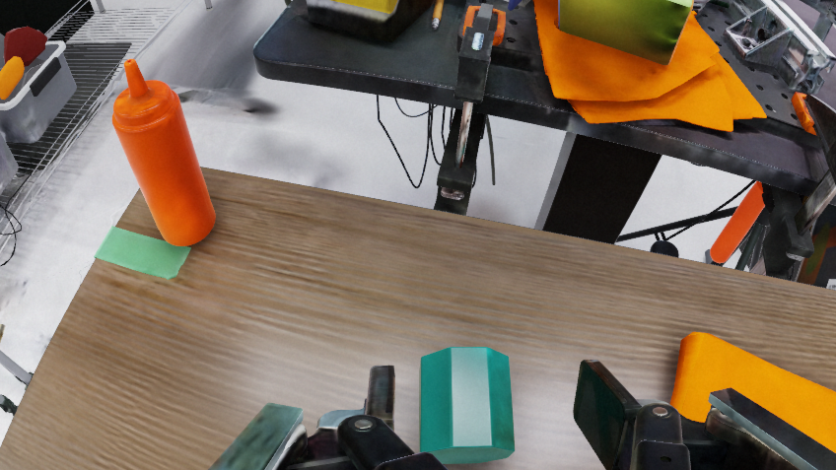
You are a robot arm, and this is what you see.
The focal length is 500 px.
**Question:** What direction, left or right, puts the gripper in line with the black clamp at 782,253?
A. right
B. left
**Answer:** A

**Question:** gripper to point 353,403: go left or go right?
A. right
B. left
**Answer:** B

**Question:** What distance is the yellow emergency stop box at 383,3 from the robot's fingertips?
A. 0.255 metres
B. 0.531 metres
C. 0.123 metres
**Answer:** A

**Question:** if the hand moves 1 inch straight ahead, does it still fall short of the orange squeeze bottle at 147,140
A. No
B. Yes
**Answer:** B

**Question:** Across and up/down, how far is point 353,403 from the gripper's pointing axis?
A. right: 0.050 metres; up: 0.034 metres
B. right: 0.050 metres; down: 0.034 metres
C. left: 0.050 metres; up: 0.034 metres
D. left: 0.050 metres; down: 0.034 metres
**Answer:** D

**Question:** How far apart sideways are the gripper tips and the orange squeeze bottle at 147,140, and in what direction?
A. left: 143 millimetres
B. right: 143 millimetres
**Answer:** A

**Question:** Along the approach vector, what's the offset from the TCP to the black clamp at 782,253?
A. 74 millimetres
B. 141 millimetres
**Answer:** B

